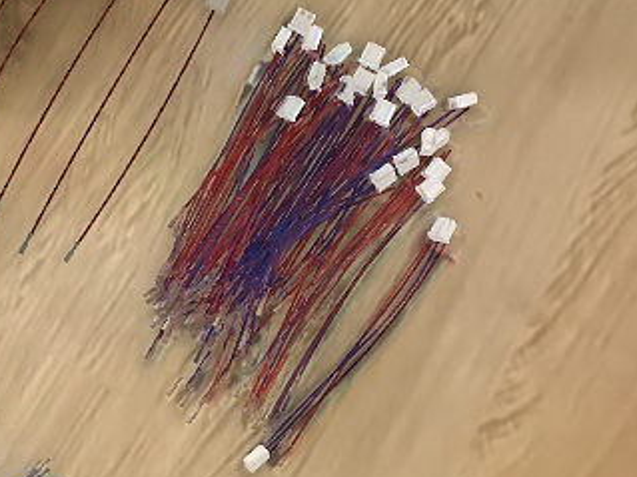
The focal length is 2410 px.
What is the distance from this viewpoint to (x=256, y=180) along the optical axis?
932mm

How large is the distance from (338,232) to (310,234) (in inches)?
0.43

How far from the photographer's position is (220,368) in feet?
3.013

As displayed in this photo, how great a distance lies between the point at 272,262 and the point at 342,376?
2.02 inches

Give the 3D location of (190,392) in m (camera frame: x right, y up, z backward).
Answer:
(-0.048, -0.058, -0.914)

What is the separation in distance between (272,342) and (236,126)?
8.6cm

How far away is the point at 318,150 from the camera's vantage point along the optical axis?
0.942 meters

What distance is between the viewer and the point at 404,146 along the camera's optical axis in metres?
0.948

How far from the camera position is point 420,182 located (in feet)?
3.111

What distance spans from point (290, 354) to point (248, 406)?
2.6 centimetres

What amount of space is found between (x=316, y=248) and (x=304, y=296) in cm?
1.9

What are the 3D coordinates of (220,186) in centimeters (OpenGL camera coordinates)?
(-3.8, 2.0, -93.3)

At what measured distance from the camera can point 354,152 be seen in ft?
3.101

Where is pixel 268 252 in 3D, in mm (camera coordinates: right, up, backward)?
(-19, -5, -926)

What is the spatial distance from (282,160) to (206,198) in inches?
1.32

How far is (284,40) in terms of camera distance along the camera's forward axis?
945mm

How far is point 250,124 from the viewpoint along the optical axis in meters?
0.942

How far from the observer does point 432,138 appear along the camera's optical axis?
0.940 metres
